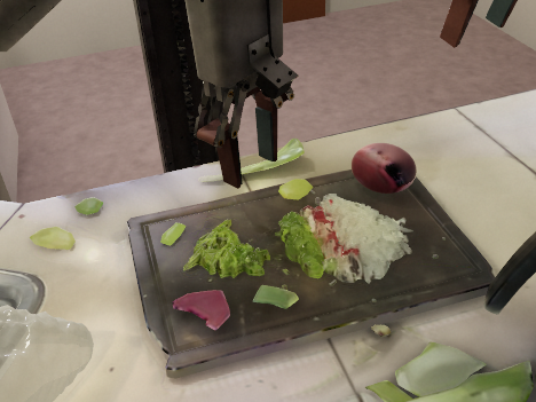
### The purplish-red round produce located at (372, 164): how wide (millimeters)? Leave out the unit.
68

### How far away does the purplish-red round produce located at (372, 164) sit from the point where this was shot (millimeters)? Leave out the unit.
629

